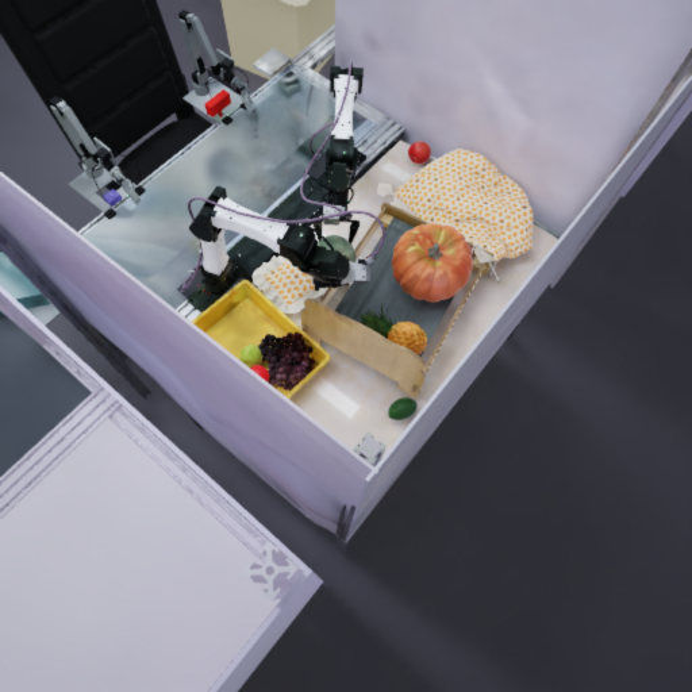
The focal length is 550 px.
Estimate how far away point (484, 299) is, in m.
1.76
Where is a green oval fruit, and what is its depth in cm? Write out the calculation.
Pixel: (400, 412)
Edge pixels: (389, 408), (417, 408)
Span in the image = 417 − 389 = 28 px
Real span ≈ 8.0 cm
Depth = focal length × real span / span in the image = 550 × 8.0 / 28 = 157.1 cm
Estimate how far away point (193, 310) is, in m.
1.72
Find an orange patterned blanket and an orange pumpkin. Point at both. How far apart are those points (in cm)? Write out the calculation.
Orange patterned blanket: at (441, 183), depth ≈ 183.9 cm
Orange pumpkin: at (425, 257), depth ≈ 156.7 cm
Offset in the image plane ≈ 30.5 cm
Depth offset = 183.9 − 156.7 = 27.2 cm
Distance = √(offset in the image plane² + depth offset²) = √(30.5² + 27.2²) = 40.9 cm
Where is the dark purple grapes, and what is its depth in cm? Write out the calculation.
Pixel: (295, 365)
Edge pixels: (267, 365), (311, 352)
Span in the image = √((311 − 267)² + (365 − 352)²) = 46 px
Real span ≈ 13.6 cm
Depth = focal length × real span / span in the image = 550 × 13.6 / 46 = 162.6 cm
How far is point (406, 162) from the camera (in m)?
1.97
